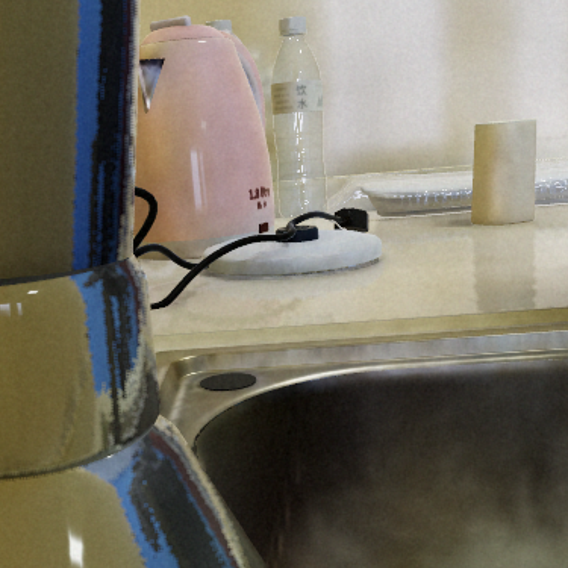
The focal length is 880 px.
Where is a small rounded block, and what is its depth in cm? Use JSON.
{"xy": [499, 152], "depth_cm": 86.2}
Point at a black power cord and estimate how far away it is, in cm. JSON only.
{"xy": [358, 223], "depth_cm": 87.9}
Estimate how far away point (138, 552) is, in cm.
6.8
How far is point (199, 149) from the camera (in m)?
0.82
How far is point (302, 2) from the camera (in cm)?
107.1
